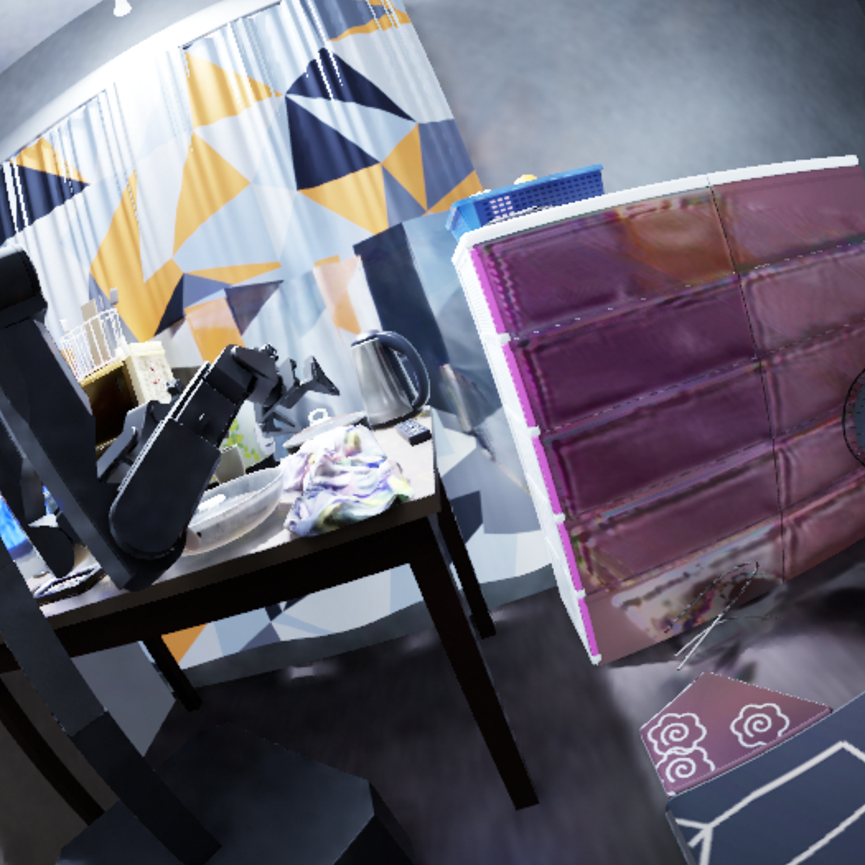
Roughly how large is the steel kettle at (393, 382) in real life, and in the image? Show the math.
True span ~ 21.2 cm
Endpoints: (381, 331), (401, 414)
Span in the image = sqrt((401 - 381)**2 + (414 - 331)**2) = 85 px
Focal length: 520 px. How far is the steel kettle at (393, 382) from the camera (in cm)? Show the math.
Distance = focal length * true span / span in the image = 520 * 21.2 / 85 = 129.7 cm
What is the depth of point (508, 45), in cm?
124.1
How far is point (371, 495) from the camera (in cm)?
73.2
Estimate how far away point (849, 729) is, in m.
0.671
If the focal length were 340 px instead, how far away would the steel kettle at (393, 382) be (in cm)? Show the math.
Distance = focal length * true span / span in the image = 340 * 21.2 / 85 = 84.8 cm
